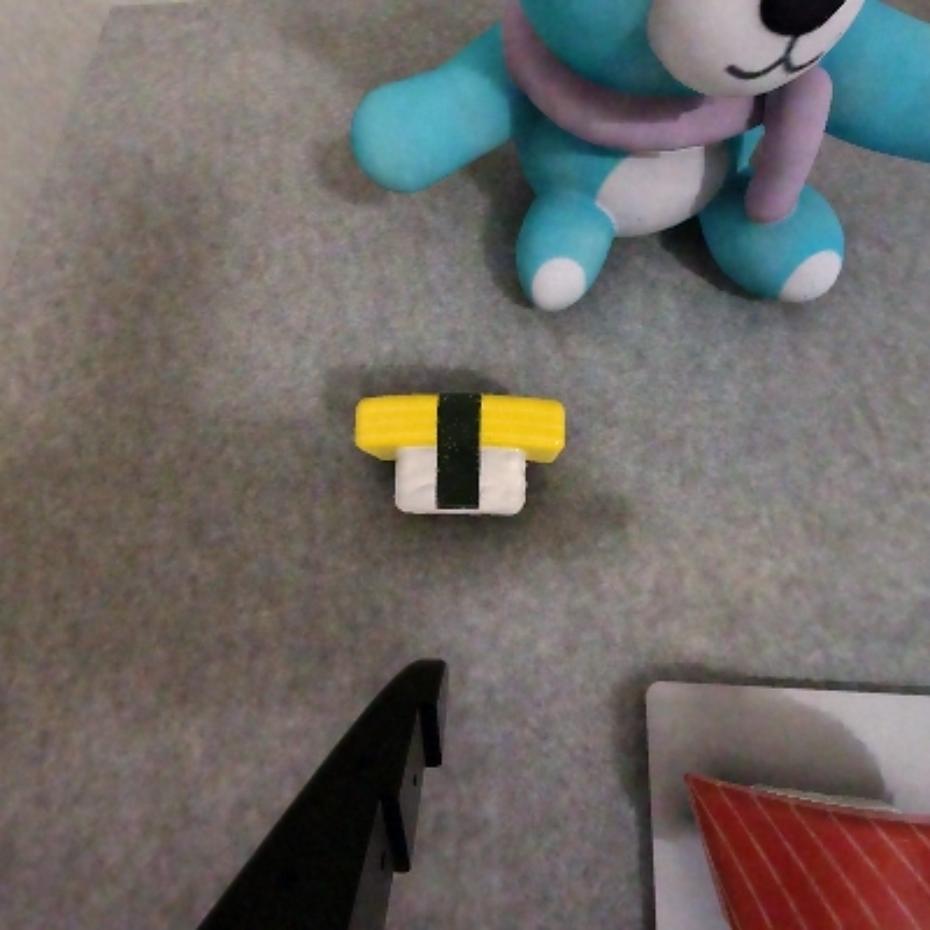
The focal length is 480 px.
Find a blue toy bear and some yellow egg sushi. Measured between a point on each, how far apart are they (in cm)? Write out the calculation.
Blue toy bear: pixel (601, 70), depth: about 8.2 cm
Yellow egg sushi: pixel (484, 473), depth: about 9.4 cm
Offset across the image: about 7.2 cm
Depth offset = 9.4 - 8.2 = 1.2 cm
Total distance = sqrt(offset across the image^2 + depth offset^2) = sqrt(7.2^2 + 1.2^2) = 7.3 cm
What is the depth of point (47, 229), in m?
0.15
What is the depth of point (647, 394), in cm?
11.7
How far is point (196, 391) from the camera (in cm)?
12.5
